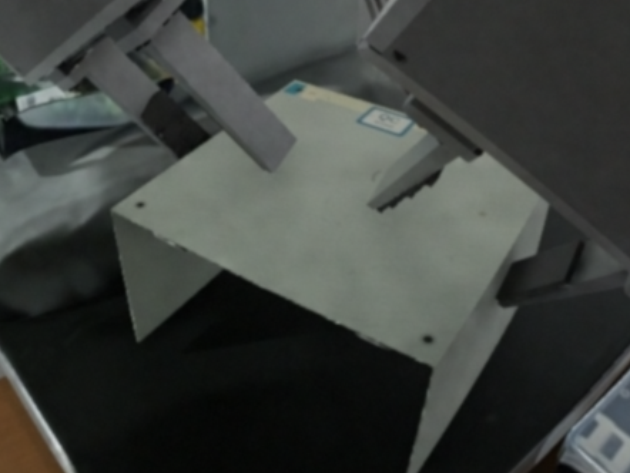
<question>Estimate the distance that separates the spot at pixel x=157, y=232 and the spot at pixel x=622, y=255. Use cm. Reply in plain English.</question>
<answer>About 18.2 centimetres, straight-line.</answer>
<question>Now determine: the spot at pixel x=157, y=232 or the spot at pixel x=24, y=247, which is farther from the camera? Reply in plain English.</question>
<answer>I think the spot at pixel x=24, y=247.</answer>
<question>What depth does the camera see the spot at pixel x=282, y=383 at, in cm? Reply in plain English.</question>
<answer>Roughly 35.8 centimetres from the viewpoint.</answer>
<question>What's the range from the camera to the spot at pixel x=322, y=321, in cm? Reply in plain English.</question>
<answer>It's roughly 39.3 centimetres from the lens.</answer>
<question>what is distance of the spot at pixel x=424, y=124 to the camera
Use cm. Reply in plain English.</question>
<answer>Depth: 20.0 centimetres.</answer>
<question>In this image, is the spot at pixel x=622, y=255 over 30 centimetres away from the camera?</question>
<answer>no</answer>
